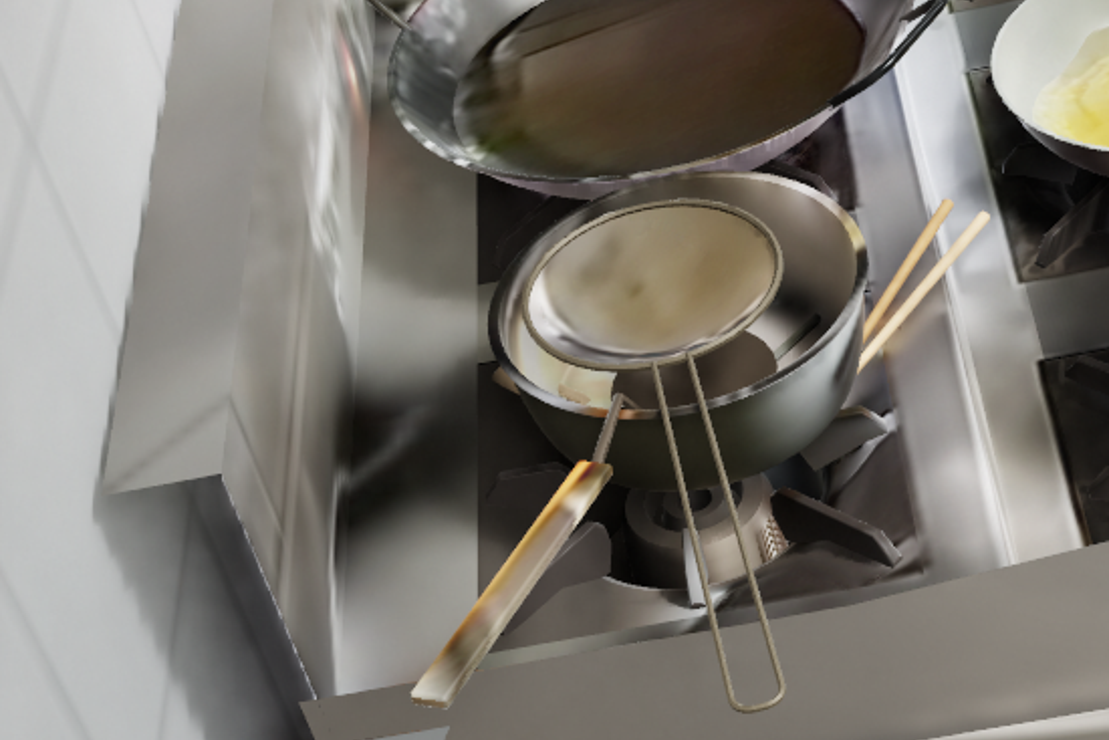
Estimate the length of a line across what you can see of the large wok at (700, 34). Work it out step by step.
True size ≈ 45.2 cm
Opposite edges: (387, 74), (947, 3)
Size in pixels = √((947 - 387)² + (74 - 3)²) = 564 px
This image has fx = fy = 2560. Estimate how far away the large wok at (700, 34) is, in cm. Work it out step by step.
Depth = focal length · true size / size in pixels = 2560 · 45.2 / 564 = 205.2 cm
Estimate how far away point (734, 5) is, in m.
2.091
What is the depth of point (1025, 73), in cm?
213.2
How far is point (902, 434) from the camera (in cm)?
177.2
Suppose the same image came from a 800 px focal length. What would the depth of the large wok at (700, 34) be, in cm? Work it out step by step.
Depth = focal length · true size / size in pixels = 800 · 45.2 / 564 = 64.1 cm
